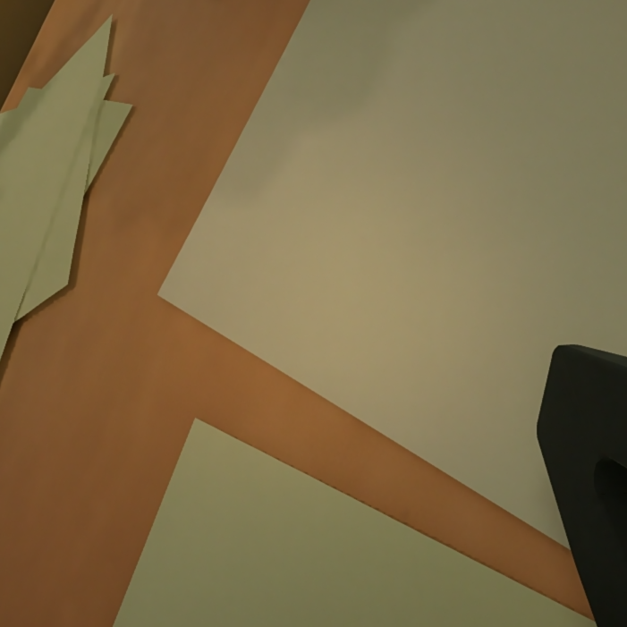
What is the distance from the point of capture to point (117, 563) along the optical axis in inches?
9.27

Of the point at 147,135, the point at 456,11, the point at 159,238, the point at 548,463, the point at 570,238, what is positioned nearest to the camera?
the point at 548,463

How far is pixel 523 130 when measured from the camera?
0.591 ft

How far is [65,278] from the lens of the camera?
1.165ft

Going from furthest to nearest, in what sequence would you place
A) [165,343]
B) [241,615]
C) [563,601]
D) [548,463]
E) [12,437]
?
[12,437]
[165,343]
[241,615]
[563,601]
[548,463]

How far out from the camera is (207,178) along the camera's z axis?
0.298 m

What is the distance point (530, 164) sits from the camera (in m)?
0.174

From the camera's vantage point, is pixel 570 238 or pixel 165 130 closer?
pixel 570 238

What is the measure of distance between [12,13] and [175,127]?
0.554 meters

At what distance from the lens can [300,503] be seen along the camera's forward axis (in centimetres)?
18.6

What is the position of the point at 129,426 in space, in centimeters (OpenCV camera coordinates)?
(-8.6, 5.3, 26.4)

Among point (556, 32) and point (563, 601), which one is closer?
point (563, 601)

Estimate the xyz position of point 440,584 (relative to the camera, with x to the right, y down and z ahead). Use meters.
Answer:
(0.033, 0.071, 0.148)

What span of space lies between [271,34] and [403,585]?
279 mm

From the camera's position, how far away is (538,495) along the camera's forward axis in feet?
0.460

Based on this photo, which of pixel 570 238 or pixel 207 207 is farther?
pixel 207 207

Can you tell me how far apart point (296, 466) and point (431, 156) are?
0.119 metres

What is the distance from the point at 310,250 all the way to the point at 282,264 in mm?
15

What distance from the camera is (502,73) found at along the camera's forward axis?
19.4cm

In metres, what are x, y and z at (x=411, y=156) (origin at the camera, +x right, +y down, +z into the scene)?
(0.036, -0.058, 0.207)

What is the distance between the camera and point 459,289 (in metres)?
0.175

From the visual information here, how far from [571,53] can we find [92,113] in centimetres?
36.6

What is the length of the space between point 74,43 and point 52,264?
291mm
